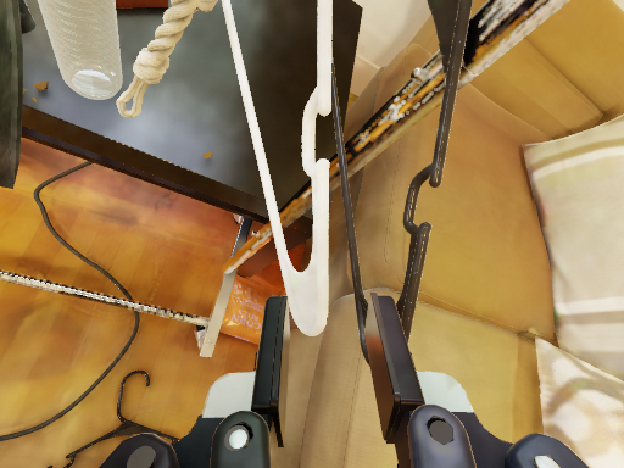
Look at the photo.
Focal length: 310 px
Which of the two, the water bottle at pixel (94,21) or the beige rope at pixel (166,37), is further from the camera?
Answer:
The water bottle is more distant.
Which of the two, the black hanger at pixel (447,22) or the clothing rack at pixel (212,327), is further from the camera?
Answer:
The clothing rack is more distant.
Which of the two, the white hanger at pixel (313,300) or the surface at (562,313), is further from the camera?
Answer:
The surface at (562,313) is more distant.
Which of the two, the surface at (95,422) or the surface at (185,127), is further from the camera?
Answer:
The surface at (95,422) is more distant.
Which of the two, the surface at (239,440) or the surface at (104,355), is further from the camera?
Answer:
The surface at (104,355) is more distant.
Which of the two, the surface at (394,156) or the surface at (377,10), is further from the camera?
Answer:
The surface at (377,10) is more distant.
